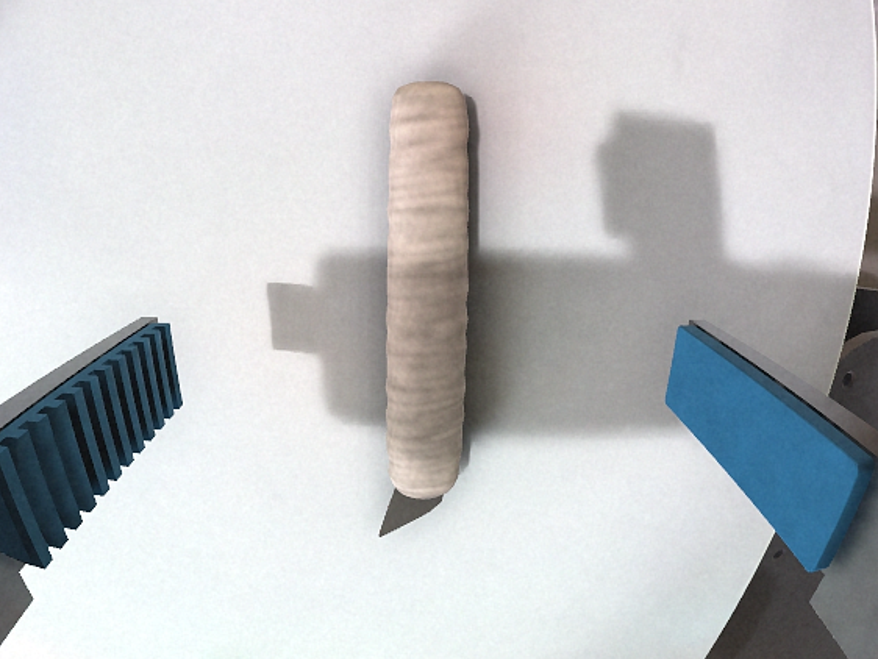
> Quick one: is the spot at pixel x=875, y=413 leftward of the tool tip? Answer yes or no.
no
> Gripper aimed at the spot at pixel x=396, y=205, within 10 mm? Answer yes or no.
no
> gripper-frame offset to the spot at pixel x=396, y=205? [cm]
left by 0.6 cm, up by 2.5 cm and forward by 2.6 cm
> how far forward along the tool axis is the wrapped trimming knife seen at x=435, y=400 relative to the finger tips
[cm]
about 2.4 cm
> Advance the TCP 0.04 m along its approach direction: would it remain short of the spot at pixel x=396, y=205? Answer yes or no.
no
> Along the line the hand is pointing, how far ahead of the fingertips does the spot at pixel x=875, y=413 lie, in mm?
about 136 mm
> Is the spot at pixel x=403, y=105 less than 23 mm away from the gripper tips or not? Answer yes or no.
no
